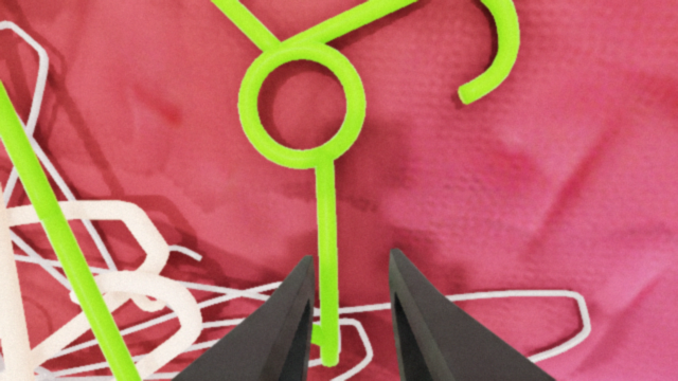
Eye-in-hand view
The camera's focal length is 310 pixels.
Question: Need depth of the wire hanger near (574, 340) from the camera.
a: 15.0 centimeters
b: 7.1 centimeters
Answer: a

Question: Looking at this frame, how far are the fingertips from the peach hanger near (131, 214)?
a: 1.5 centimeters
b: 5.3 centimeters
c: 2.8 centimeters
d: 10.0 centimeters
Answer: d

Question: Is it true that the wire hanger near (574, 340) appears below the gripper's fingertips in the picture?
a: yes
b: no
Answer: a

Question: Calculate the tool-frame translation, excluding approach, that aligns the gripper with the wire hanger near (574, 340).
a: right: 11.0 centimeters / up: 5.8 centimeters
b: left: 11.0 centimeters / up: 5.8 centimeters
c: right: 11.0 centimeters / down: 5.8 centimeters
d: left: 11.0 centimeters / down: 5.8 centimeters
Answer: c

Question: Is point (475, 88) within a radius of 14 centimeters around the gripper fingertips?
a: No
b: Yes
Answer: b

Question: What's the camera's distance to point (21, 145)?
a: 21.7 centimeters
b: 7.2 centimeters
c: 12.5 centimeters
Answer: c

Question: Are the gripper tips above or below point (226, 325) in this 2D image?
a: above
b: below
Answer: a

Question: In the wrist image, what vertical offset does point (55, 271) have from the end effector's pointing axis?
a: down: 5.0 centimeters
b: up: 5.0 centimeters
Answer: a

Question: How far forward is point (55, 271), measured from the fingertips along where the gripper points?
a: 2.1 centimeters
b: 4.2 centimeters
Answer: b

